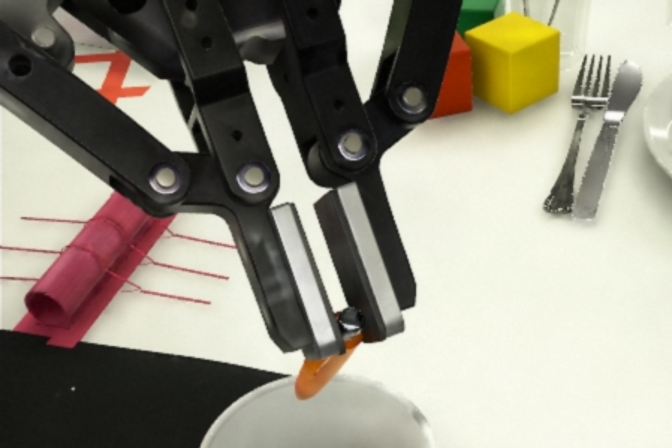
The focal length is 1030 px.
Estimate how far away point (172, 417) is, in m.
0.533
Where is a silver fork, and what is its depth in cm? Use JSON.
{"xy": [563, 201], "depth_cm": 65.2}
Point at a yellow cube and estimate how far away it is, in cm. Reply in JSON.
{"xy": [517, 47], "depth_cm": 71.9}
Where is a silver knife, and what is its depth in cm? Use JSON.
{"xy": [632, 86], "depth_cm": 76.0}
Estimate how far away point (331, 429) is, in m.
0.421
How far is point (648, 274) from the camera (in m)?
0.595
